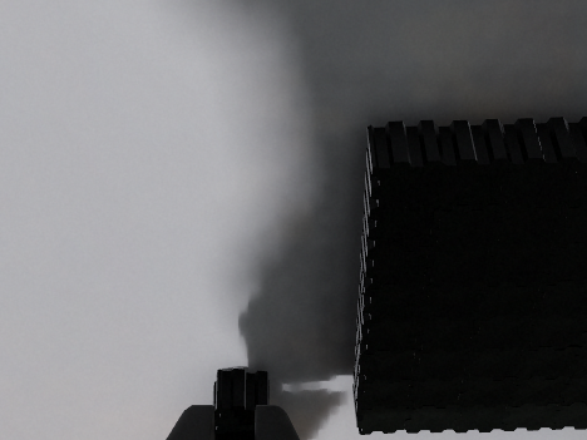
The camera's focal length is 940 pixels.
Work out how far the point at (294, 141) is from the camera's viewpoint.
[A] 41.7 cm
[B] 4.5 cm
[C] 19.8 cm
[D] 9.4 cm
D
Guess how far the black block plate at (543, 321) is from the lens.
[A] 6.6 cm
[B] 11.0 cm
B
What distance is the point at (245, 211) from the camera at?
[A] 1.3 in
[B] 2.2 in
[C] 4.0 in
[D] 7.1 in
C
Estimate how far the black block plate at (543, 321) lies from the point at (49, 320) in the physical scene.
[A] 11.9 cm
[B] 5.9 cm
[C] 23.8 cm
B
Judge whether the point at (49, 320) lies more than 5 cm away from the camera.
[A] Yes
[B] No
A
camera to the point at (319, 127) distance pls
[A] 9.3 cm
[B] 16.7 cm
A
